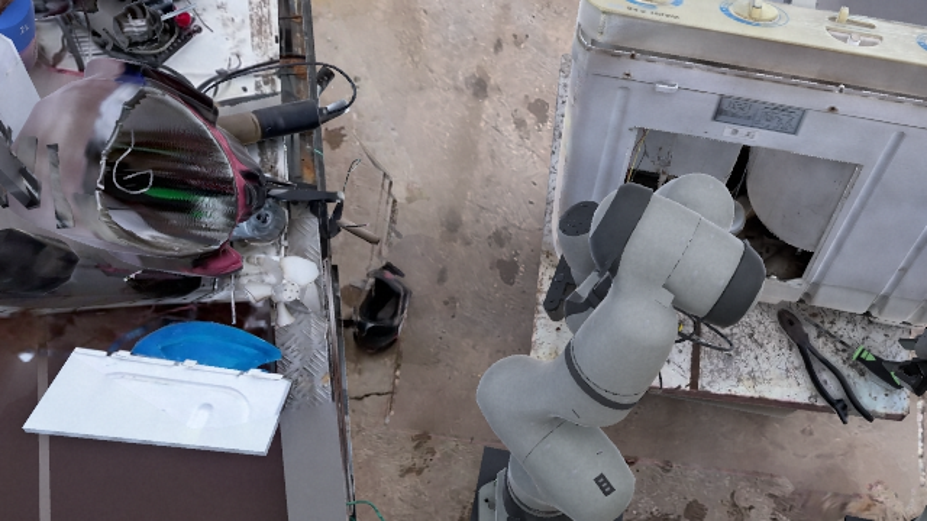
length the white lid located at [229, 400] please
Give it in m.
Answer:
0.37 m
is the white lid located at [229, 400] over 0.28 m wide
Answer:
nope
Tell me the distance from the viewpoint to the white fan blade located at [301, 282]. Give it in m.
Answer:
2.47 m
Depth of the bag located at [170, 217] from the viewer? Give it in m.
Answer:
2.41 m
